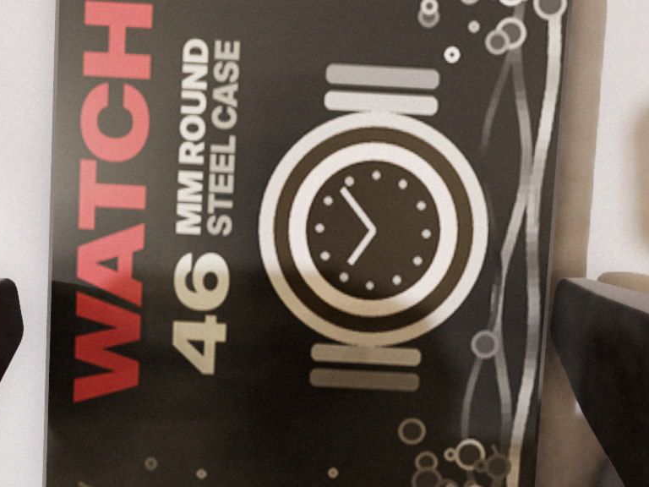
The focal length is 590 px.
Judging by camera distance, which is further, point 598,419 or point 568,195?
point 568,195

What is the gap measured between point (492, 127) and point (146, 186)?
0.057 m

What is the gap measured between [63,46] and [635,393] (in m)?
0.096

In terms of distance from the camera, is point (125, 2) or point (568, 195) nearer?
point (125, 2)

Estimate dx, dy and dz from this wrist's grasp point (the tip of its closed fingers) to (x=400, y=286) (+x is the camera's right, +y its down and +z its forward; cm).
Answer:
(1.9, -0.4, 0.0)

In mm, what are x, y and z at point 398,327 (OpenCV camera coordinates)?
(12, 14, 98)

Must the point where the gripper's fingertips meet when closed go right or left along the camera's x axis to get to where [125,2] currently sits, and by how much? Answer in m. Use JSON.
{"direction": "left", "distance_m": 0.025}

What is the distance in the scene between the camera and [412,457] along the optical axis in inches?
3.90

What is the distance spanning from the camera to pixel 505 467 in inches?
3.92

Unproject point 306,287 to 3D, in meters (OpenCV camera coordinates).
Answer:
(-0.003, 0.007, 0.097)

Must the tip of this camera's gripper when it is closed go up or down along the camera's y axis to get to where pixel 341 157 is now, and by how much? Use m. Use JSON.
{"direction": "up", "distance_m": 0.025}

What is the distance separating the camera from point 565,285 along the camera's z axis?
3.62 inches

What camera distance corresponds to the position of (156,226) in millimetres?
96

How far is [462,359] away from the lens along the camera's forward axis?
0.098 m

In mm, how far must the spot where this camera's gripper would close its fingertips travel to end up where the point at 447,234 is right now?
29

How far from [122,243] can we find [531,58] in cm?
7.2

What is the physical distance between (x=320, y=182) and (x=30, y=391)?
0.233ft

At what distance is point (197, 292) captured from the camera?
0.096 meters

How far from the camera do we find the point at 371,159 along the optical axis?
96mm

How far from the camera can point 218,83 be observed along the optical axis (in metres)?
0.095

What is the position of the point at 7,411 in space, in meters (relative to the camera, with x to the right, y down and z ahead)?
(-0.062, 0.033, 0.114)

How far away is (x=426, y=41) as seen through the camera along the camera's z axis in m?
0.095

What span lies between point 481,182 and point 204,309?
1.95 inches

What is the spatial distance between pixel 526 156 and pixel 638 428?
0.143 ft
